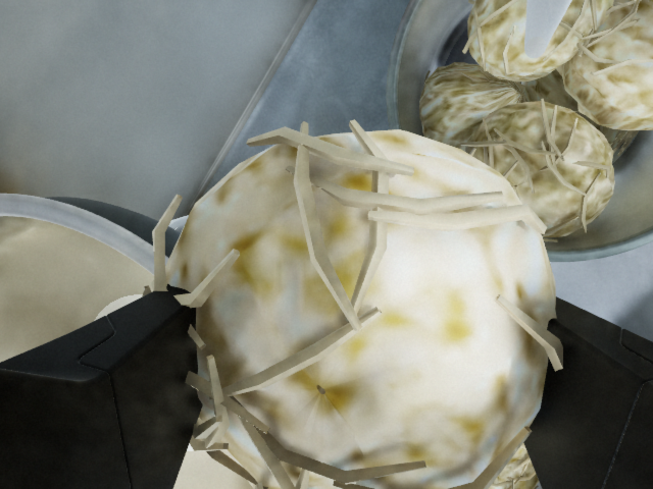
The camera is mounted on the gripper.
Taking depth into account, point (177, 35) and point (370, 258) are 265 mm apart.
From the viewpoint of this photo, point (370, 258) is 73 mm away.
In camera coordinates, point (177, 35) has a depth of 287 mm.
